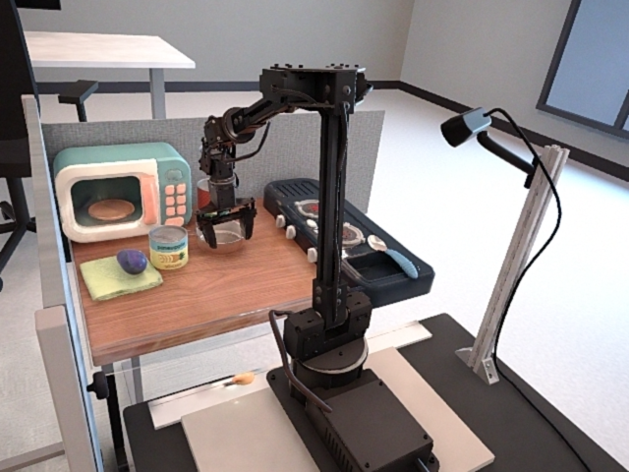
[request] What distance separates the purple egg-shaped toy seen at x=137, y=266 from the camera (cm)?
[reply] 76.7 cm.
[request] Tell me the depth offset from the teal toy microwave seen at x=155, y=178 to pixel x=408, y=243. Answer in cm.
[reply] 153.9 cm.
[request] What's the z-distance of the blue-handled spoon seen at x=372, y=243 from the camera (cm)?
[reply] 88.8 cm.
